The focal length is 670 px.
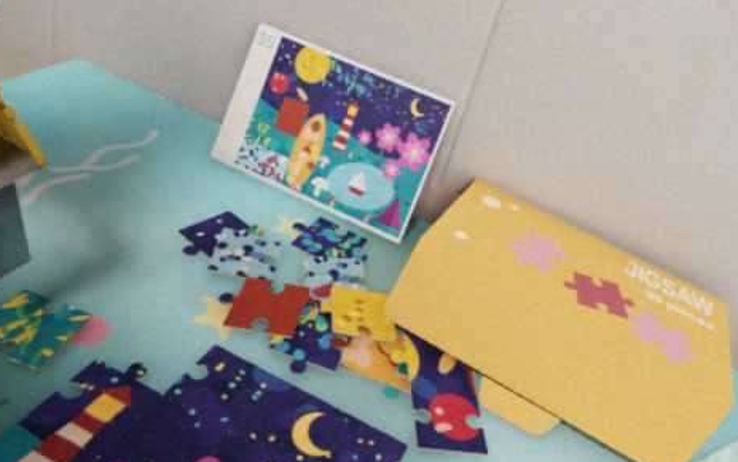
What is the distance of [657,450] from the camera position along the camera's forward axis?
1.346 ft

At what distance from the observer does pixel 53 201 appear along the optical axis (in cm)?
50.8

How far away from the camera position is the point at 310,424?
40.0cm

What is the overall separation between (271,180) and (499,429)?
28.1 cm

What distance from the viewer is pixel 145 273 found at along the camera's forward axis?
47.2 centimetres

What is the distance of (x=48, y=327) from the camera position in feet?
1.371

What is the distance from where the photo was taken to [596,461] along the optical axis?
0.422m

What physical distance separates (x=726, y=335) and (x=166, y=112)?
1.660 feet

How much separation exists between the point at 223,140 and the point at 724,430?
0.456 metres

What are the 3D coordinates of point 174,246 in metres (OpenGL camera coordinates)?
(-0.135, -0.010, -0.498)

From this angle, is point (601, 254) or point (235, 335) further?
point (601, 254)

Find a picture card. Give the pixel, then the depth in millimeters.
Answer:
[313, 112], 562 millimeters

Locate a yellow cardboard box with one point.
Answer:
(506, 274)

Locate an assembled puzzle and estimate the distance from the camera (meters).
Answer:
(113,391), 0.393 meters

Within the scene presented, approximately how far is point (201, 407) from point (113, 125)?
30.4 cm

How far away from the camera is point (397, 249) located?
0.551 meters

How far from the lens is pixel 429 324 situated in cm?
45.8

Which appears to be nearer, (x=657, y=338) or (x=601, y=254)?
(x=657, y=338)

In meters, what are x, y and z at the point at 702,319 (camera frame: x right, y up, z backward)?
(0.242, -0.065, -0.464)

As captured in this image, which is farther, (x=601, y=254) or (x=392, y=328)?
(x=601, y=254)
